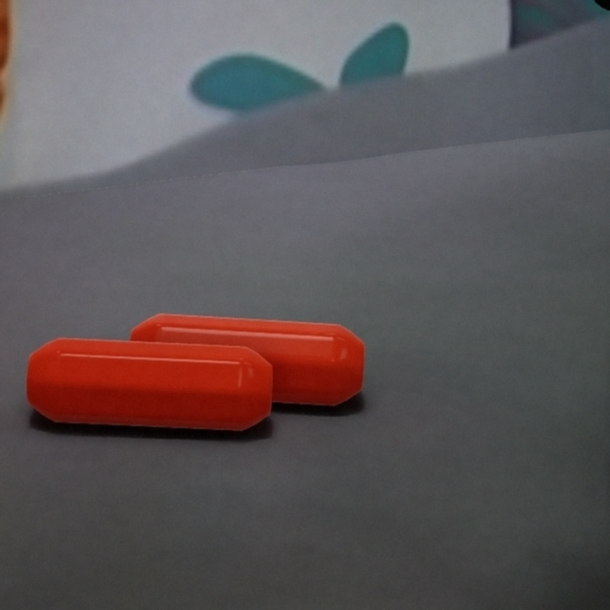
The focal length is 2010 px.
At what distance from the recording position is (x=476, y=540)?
408mm

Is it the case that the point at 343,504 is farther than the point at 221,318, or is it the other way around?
the point at 221,318

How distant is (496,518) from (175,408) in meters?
0.08

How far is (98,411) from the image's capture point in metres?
0.44

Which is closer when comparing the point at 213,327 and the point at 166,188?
the point at 213,327

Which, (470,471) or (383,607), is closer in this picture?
(383,607)

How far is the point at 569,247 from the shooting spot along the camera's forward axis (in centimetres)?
59.0

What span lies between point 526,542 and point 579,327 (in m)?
0.13

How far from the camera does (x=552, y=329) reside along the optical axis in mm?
525

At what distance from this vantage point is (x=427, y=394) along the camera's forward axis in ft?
1.57

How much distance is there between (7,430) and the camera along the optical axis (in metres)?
0.45

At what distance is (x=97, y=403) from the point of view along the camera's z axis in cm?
44.3

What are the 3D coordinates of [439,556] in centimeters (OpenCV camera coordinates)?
(2.7, 5.0, 40.1)

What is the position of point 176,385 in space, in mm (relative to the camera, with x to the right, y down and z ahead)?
(-28, 18, 442)

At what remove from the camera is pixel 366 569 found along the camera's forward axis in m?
0.39

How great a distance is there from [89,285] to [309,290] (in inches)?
2.34

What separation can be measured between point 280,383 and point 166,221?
0.14 m
